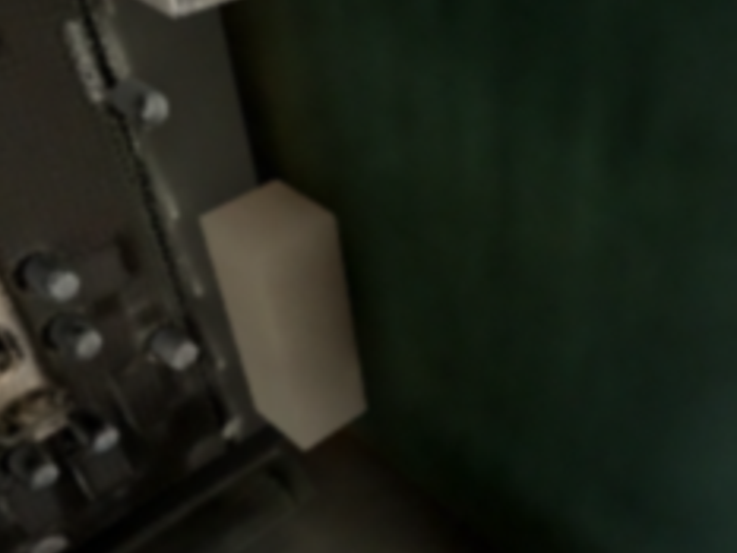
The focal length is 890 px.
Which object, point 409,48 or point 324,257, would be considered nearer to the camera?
point 409,48

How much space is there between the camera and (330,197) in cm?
19.0

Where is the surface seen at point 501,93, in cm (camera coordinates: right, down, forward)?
(2.0, -2.7, 13.5)

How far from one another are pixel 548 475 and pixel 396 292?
1.94 inches

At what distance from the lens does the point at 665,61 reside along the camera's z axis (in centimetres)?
10.8

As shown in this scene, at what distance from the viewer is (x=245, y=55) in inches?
7.50

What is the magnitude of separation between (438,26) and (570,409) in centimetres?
6.8

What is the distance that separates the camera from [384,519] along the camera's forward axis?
0.219 m

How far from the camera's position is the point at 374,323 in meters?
0.202

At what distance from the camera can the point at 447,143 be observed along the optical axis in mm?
150

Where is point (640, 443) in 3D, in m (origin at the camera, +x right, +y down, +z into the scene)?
(0.046, 0.028, 0.145)

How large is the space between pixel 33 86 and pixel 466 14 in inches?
3.02

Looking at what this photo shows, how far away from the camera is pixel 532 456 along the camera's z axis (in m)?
0.175

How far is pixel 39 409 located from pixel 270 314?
0.048m

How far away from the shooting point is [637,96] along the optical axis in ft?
0.374

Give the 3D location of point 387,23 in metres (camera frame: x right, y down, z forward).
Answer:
(0.004, -0.040, 0.149)

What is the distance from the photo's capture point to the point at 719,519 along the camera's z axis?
137mm

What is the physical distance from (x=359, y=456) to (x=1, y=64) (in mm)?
124

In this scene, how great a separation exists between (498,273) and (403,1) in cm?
4.6
